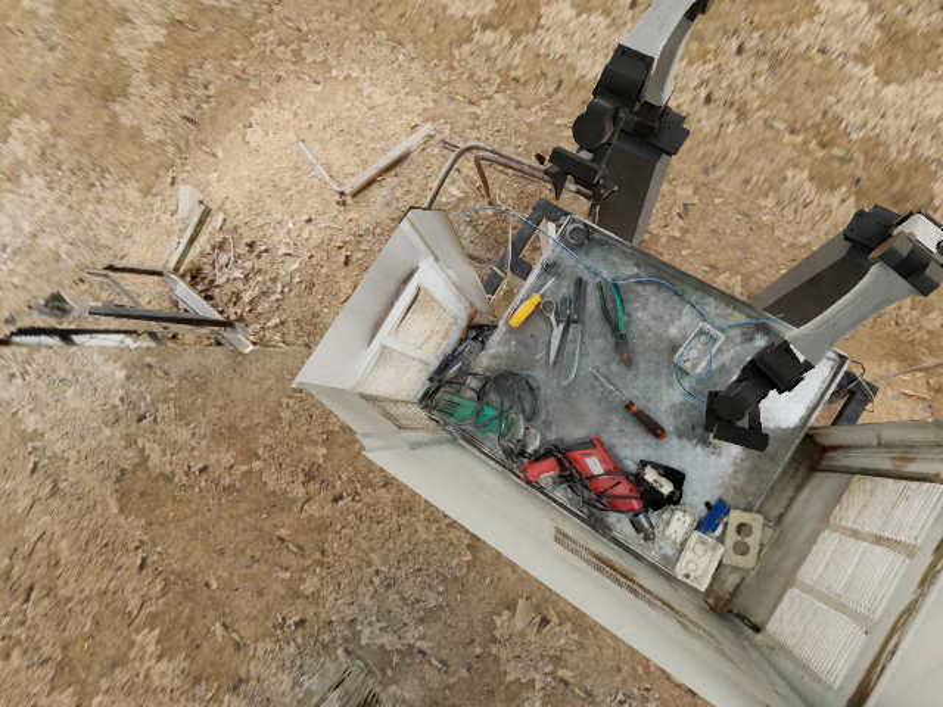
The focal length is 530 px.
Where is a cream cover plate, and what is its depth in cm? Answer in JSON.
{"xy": [734, 560], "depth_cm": 112.2}
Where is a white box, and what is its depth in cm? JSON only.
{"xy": [703, 558], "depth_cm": 115.4}
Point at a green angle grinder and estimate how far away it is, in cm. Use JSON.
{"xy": [472, 408], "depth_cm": 120.8}
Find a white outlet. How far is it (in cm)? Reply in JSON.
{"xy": [679, 528], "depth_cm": 115.4}
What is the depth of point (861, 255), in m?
1.187
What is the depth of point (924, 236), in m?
0.927
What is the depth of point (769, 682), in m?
0.830
